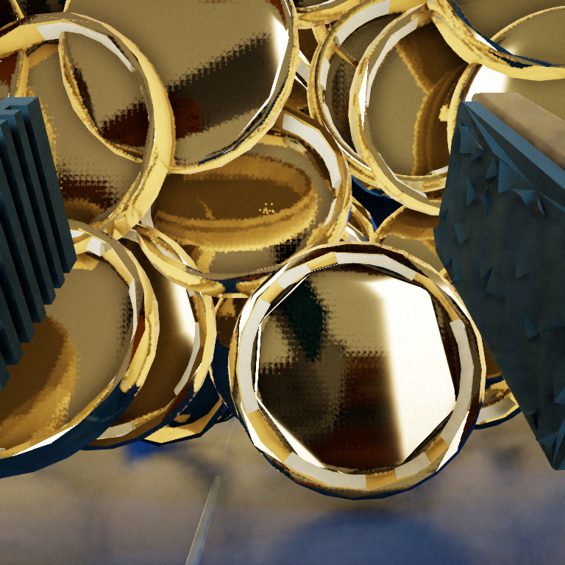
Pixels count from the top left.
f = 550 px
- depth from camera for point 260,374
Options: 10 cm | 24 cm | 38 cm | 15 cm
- 15 cm
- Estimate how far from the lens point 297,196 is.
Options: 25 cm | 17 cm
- 17 cm
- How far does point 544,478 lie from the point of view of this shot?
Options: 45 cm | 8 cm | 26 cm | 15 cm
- 15 cm
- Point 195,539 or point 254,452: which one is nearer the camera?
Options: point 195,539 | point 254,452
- point 195,539
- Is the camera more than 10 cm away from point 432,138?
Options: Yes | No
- Yes
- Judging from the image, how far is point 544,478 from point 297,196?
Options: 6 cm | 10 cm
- 10 cm
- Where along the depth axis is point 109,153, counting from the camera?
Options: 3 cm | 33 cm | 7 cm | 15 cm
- 15 cm
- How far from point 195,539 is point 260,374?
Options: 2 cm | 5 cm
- 5 cm
